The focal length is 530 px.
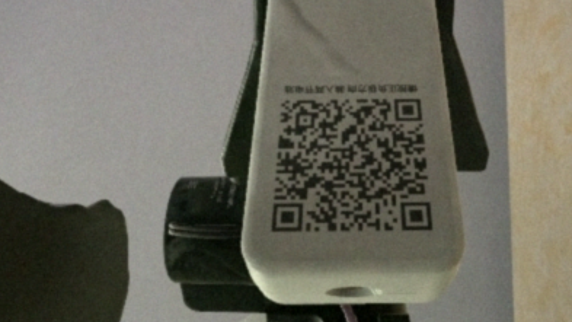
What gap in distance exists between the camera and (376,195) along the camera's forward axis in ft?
0.278

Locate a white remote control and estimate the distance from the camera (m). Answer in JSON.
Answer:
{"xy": [352, 197], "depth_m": 0.085}

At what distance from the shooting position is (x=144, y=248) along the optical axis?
2.566 feet

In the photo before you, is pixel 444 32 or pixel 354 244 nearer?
pixel 354 244

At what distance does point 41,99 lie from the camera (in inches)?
31.69

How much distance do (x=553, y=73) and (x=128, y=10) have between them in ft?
1.938

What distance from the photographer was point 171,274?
0.894ft

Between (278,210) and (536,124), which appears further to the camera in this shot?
(536,124)

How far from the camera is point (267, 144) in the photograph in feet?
0.302

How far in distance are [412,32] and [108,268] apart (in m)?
0.068

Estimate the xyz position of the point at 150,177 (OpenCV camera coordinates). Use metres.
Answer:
(-0.189, 0.021, 0.781)

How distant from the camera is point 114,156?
31.07 inches

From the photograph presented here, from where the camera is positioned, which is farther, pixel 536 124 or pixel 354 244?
pixel 536 124

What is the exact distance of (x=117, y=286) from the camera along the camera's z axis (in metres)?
0.077

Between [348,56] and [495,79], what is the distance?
2.223ft

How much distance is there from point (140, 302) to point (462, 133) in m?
0.703

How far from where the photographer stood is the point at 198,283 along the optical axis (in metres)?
0.282

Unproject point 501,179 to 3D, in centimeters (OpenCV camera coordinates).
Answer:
(30.0, 2.7, 70.5)
